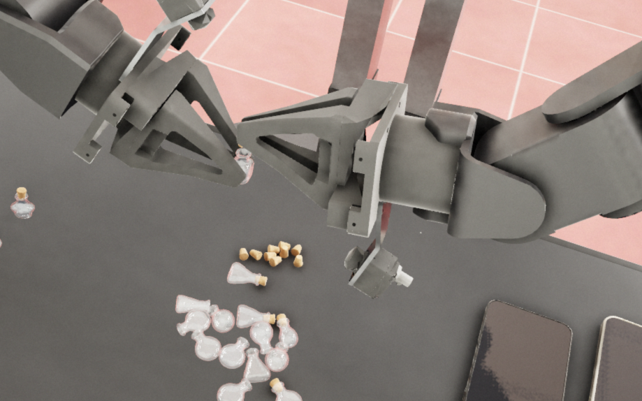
What distance separates the round glass bottle at column 275, row 360 from the camera? (Unit: cm) A rough figure will do.
=> 63 cm
Tell me whether the spot at column 42, row 160 is closer to the camera than the flask bottle at column 255, row 372. Reply YES or NO.
=> NO
How far back from the lens is the spot at column 325, row 49? (Unit: cm) A rough figure will do.
=> 229 cm
depth from camera for the black phone at column 520, row 337
(Unit: cm) A rough figure will do.
=> 70 cm
Let me know the depth of the spot at column 474, row 334. (Unit: cm) A rough figure will do.
=> 70 cm
Are the camera and the drop shaped bottle at column 290, row 334 separated by more than 100 cm? Reply YES or NO.
=> NO
